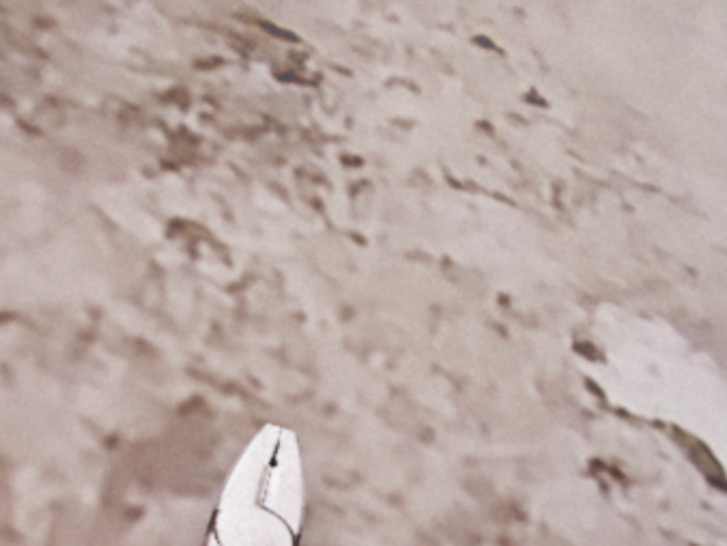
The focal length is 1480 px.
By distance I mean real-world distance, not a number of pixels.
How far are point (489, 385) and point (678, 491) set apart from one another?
7.7 cm

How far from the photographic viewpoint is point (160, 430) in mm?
467

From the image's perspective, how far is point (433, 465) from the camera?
0.49m

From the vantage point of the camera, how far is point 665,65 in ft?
2.59

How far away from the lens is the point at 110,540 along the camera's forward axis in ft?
1.40

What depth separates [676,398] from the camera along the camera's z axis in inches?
22.32

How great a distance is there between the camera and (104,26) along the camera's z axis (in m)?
0.64

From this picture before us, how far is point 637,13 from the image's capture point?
2.719 feet

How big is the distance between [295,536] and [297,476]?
0.03m

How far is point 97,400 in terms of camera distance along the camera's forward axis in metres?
0.47

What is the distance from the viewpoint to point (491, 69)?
2.372 ft

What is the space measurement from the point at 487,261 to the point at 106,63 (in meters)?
0.18

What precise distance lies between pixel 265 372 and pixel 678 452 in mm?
157

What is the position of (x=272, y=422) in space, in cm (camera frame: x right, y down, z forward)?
(-3.0, 4.9, 48.6)

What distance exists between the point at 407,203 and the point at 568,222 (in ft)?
0.25

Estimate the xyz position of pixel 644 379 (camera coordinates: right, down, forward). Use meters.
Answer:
(0.108, 0.041, 0.570)

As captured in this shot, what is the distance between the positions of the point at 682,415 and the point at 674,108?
24.1 centimetres

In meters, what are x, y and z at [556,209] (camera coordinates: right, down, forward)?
(0.084, -0.028, 0.644)
